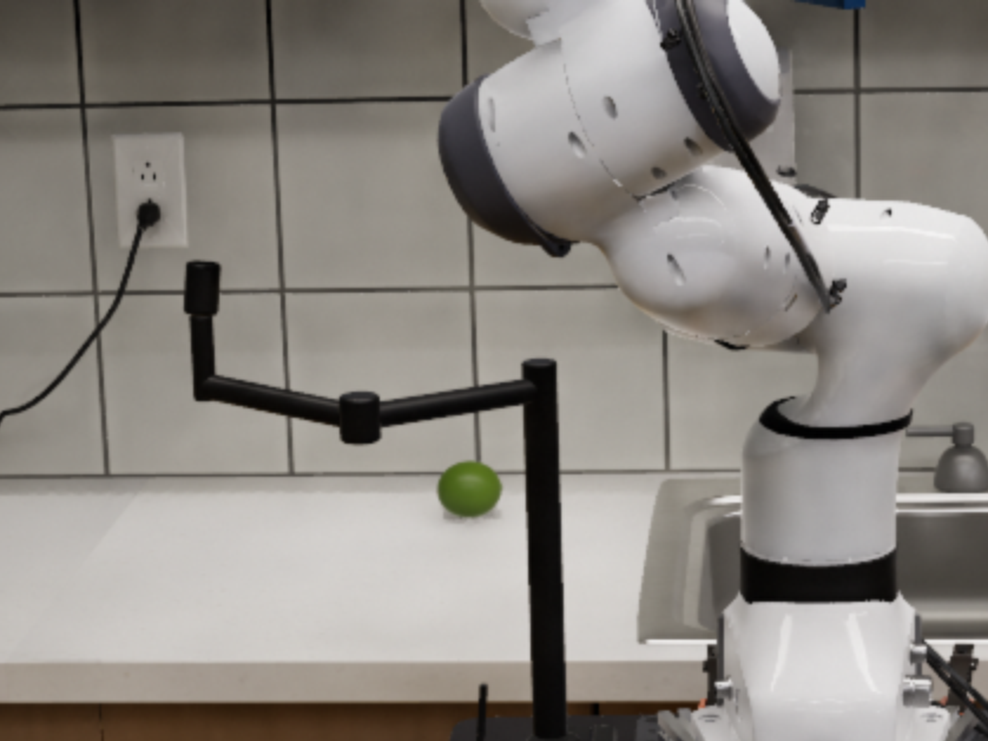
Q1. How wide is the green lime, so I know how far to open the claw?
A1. I'd estimate 0.06 meters.

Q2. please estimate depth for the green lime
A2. About 3.02 meters.

